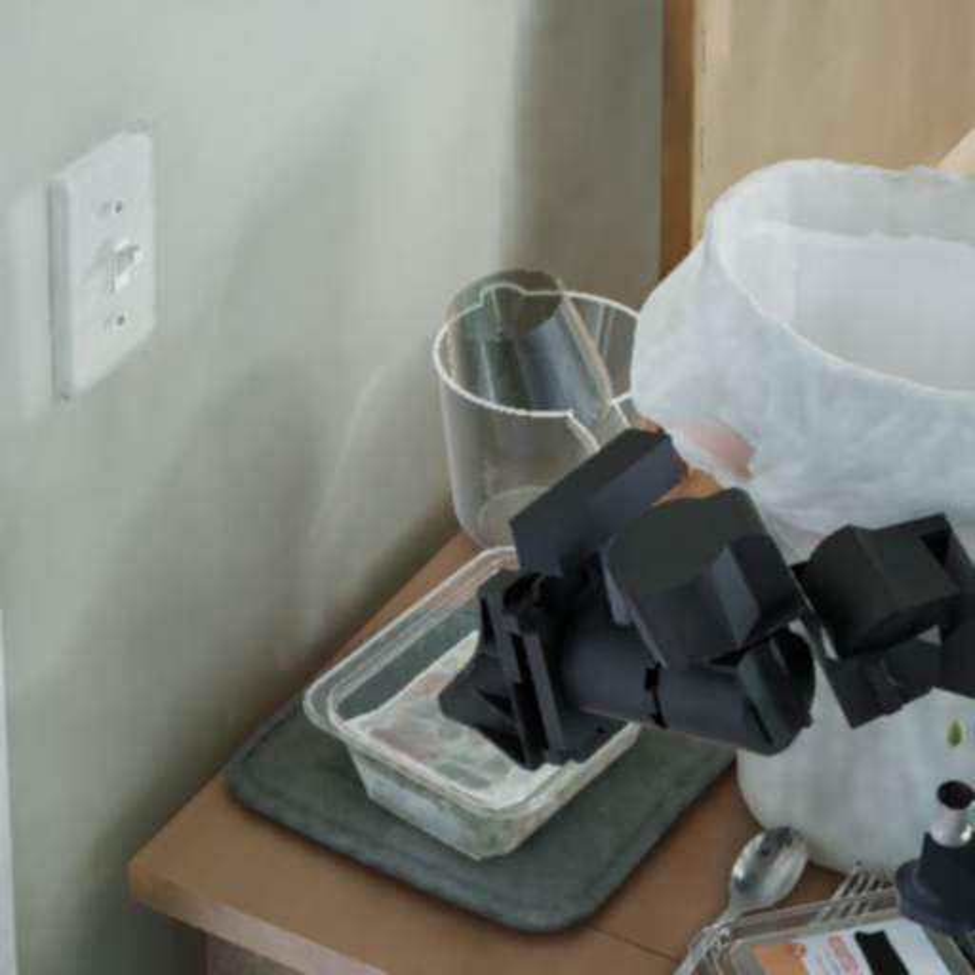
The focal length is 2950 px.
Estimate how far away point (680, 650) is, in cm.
128.1
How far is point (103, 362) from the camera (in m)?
1.36
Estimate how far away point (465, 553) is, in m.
1.74
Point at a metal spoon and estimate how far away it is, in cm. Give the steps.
Location: (766, 857)
Opposite edges: (735, 865), (788, 892)
Span in the image = √((788 − 735)² + (892 − 865)²) = 59 px
Actual span ≈ 3.1 cm
Depth = focal length × actual span / span in the image = 2950 × 3.1 / 59 = 155.0 cm
